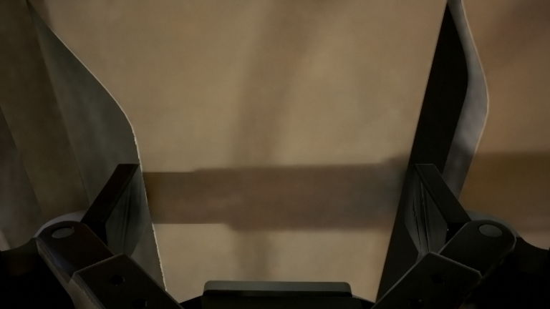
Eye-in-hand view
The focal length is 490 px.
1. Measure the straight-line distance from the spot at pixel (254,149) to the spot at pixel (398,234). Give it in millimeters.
Around 243 millimeters
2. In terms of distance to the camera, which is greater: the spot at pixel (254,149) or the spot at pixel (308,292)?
The spot at pixel (254,149)
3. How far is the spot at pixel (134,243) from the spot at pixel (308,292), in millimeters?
Around 71 millimeters
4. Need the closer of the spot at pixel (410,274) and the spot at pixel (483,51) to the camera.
The spot at pixel (410,274)
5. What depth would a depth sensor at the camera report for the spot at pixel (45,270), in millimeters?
Around 112 millimeters
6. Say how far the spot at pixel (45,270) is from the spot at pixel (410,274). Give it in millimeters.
Around 80 millimeters
